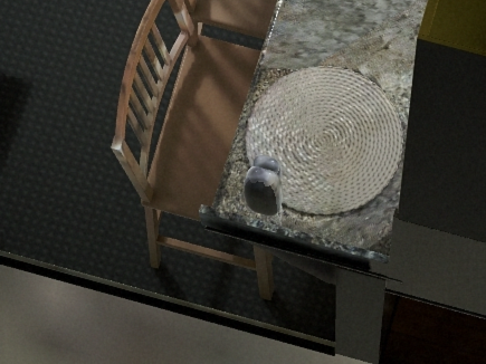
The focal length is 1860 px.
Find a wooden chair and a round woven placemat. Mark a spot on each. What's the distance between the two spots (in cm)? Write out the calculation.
Wooden chair: pixel (205, 152), depth: about 479.6 cm
Round woven placemat: pixel (343, 118), depth: about 451.9 cm
Gap in the image plane: about 37.0 cm
Depth gap = 479.6 - 451.9 = 27.7 cm
Total distance = sqrt(gap in the image plane^2 + depth gap^2) = sqrt(37.0^2 + 27.7^2) = 46.2 cm
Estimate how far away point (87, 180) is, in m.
5.479
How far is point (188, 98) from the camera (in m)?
4.846
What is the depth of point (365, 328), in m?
4.929
